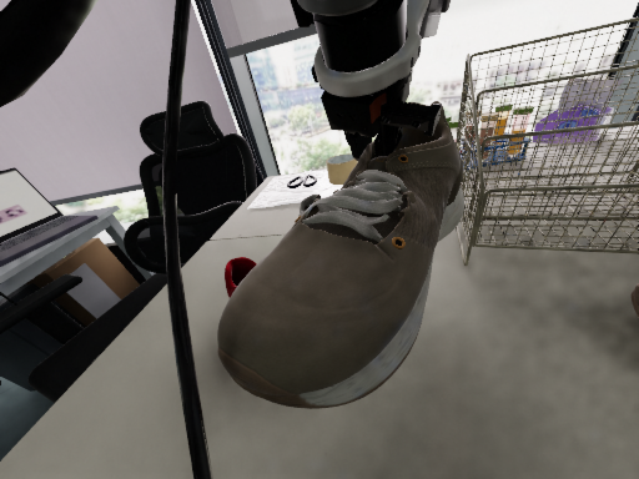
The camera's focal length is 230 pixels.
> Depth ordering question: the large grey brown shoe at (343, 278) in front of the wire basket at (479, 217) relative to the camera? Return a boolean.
True
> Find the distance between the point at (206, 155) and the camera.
35.7 in.
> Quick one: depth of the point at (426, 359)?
8.9 in.
